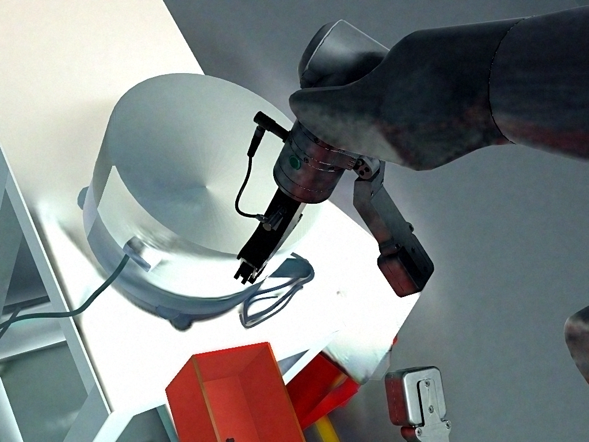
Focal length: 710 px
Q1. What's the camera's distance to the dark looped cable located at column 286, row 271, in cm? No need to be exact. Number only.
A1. 96

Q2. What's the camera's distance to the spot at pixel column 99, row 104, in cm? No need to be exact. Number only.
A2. 100

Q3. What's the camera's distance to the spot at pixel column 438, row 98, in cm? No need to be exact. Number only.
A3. 42

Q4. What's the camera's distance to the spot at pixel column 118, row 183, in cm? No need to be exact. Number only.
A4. 75

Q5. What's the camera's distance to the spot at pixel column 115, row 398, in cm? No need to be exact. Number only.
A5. 77

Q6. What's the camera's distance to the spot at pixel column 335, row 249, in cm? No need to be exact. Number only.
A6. 148

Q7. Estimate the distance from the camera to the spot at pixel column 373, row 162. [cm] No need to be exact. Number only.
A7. 58

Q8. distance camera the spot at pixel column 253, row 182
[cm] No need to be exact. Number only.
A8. 92

